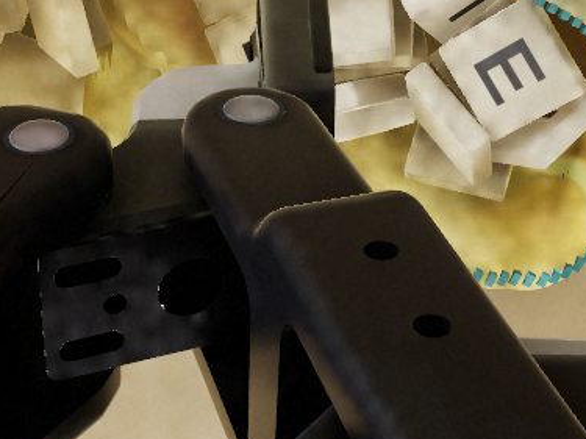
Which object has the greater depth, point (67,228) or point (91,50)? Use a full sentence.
Of point (67,228) and point (91,50), the one farther from the camera is point (91,50).
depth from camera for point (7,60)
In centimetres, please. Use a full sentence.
Along the camera's viewing axis, point (7,60) is 24.8 cm out.
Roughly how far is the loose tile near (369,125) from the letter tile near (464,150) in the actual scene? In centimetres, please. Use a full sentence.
A straight line from the loose tile near (369,125) to the letter tile near (464,150) would be 1.8 cm long.
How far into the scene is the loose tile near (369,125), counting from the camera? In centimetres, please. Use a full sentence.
The estimated depth of the loose tile near (369,125) from the camera is 25.0 cm.
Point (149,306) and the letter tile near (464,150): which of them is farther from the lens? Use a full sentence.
From the camera's viewpoint, the farther of point (149,306) and the letter tile near (464,150) is the letter tile near (464,150).
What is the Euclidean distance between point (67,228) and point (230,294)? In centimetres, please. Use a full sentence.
From point (67,228) to point (230,294) it is 1.8 cm.
